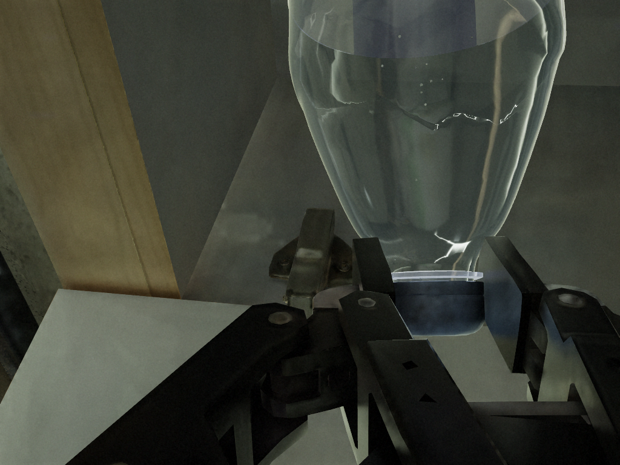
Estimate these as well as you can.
- The spot at (567, 425) is how far from the camera?
- 9.2 centimetres
- Who's closer to the camera, the spot at (357, 245) or the spot at (376, 352)?
- the spot at (376, 352)
- Give the depth of the spot at (36, 78) relative to the camera.
- 23.6 centimetres
